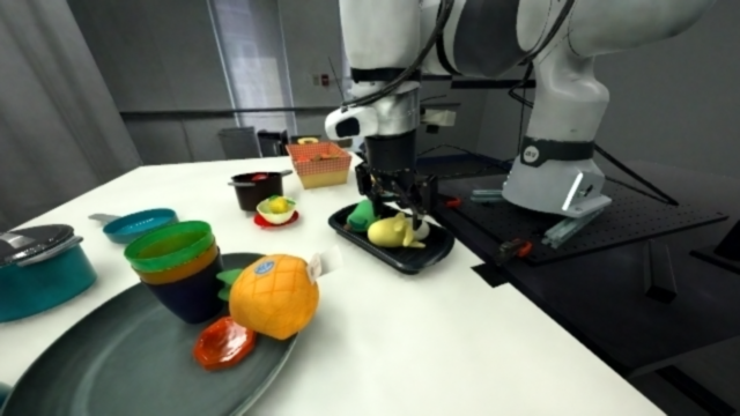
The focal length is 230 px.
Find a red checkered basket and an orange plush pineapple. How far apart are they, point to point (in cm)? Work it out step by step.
Red checkered basket: at (335, 170), depth ~ 72.2 cm
Orange plush pineapple: at (271, 291), depth ~ 21.3 cm
Difference across the image ~ 19.8 cm
Depth difference = 72.2 - 21.3 = 50.9 cm
Total distance = sqrt(difference across the image**2 + depth difference**2) = sqrt(19.8**2 + 50.9**2) = 54.6 cm
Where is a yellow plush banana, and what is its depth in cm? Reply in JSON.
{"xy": [402, 236], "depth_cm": 41.9}
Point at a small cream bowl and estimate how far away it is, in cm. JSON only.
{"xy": [265, 206], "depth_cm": 53.0}
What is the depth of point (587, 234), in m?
0.475
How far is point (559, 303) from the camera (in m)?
0.328
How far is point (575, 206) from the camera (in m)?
0.473
